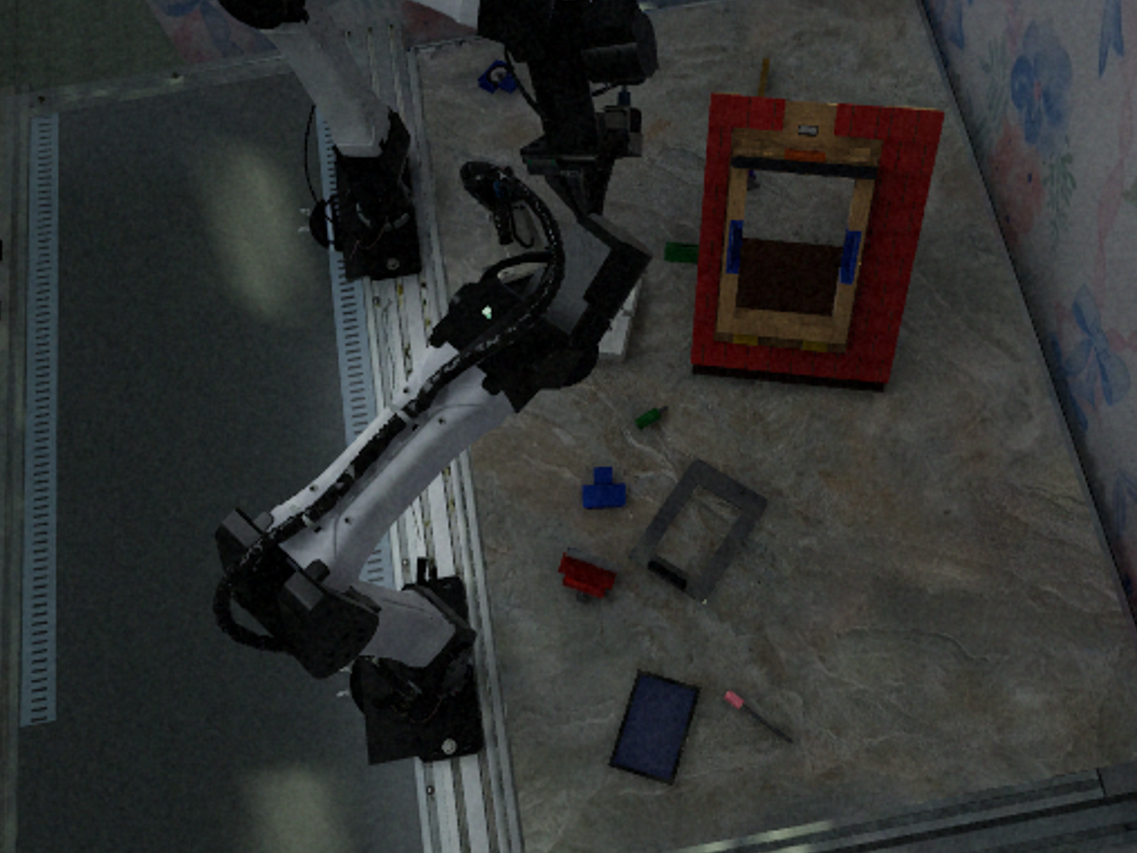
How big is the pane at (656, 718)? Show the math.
Physical size: about 10.9 cm
Edges: (640, 776), (669, 677)
Size in pixels = sqrt((669 - 640)^2 + (776 - 677)^2) = 103 px
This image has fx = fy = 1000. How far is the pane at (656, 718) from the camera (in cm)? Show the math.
Distance = focal length * physical size / size in pixels = 1000 * 10.9 / 103 = 105.8 cm
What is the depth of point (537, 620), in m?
1.127
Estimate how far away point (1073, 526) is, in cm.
114.0
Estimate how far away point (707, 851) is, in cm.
105.6
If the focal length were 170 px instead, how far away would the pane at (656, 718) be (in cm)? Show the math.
Distance = focal length * physical size / size in pixels = 170 * 10.9 / 103 = 18.0 cm
